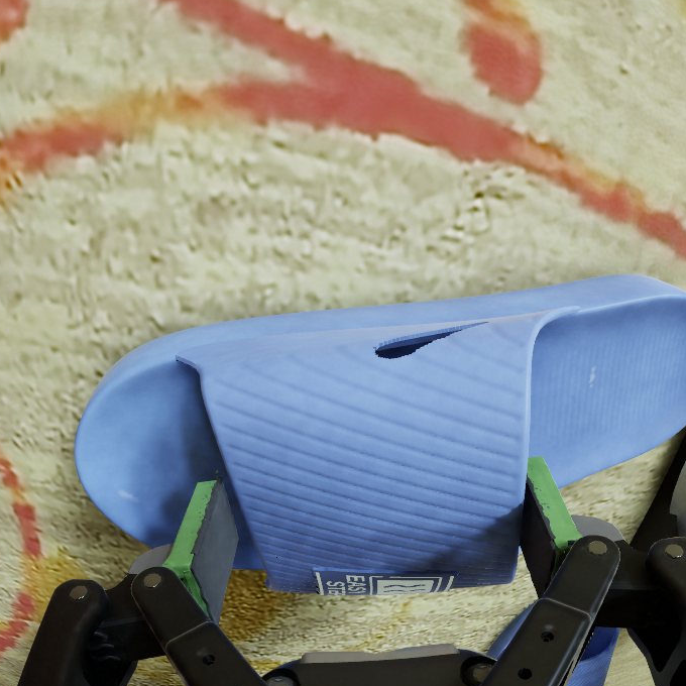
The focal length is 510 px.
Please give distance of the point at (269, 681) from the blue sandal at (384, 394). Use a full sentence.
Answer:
The actual distance between the point at (269, 681) and the blue sandal at (384, 394) is close to 76 millimeters.
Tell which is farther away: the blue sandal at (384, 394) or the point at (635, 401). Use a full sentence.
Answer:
Of the blue sandal at (384, 394) and the point at (635, 401), the camera is farther from the point at (635, 401).
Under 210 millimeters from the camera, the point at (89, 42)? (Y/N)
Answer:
Y
